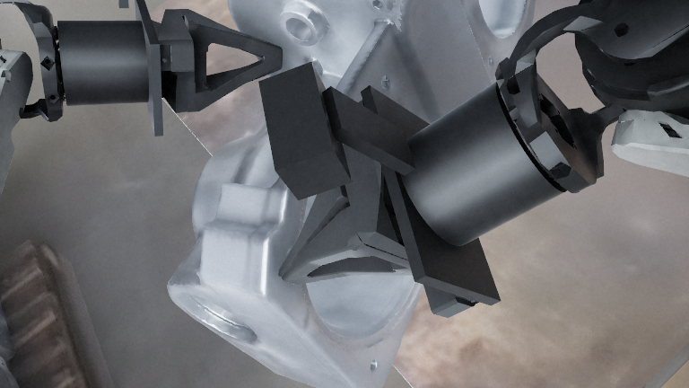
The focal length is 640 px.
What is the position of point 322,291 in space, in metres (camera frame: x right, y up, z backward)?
(-0.017, -0.074, -0.484)

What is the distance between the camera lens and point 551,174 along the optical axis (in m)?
0.257

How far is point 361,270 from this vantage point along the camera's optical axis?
1.117 ft

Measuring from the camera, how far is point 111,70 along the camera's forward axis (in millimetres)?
423

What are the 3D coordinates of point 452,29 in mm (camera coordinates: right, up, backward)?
(80, 122, -475)

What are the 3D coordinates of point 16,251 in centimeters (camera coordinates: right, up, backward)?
(-78.0, -13.8, -152.3)

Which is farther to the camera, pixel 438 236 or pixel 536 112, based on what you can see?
pixel 438 236

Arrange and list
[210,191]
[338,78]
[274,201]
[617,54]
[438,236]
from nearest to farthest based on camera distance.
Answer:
[617,54]
[438,236]
[274,201]
[210,191]
[338,78]

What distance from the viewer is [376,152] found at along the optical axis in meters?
0.248

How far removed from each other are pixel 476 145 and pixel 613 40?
6.5 cm

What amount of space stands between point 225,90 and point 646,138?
0.317 meters

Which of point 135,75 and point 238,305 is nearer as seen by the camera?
point 238,305

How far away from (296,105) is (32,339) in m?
1.283

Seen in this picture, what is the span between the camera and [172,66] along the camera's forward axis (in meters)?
0.414

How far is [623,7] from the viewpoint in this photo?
0.750 ft

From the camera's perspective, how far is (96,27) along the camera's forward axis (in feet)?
1.396

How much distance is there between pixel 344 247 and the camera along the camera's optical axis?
29.4cm

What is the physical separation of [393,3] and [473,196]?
0.178m

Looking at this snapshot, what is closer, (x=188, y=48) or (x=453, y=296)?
(x=453, y=296)

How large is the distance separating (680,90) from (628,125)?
0.094ft

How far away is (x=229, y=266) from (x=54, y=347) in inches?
41.32

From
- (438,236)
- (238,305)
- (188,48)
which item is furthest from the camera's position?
(188,48)

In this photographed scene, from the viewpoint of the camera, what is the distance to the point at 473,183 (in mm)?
269
